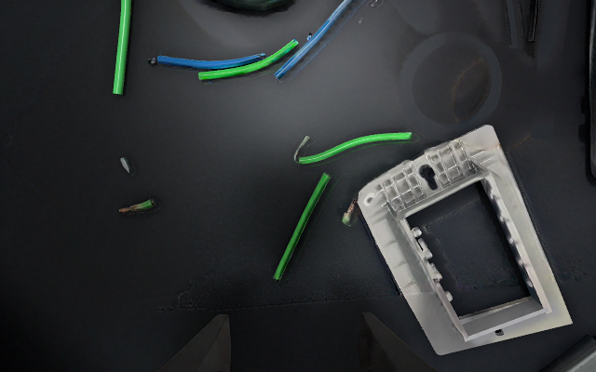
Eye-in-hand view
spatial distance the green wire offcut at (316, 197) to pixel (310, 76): 5 centimeters
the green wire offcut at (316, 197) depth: 18 centimeters
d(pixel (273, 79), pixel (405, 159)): 7 centimeters
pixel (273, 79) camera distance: 18 centimeters
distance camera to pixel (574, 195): 19 centimeters
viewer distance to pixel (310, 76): 18 centimeters
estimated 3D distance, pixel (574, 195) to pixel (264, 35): 16 centimeters
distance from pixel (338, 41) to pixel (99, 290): 16 centimeters
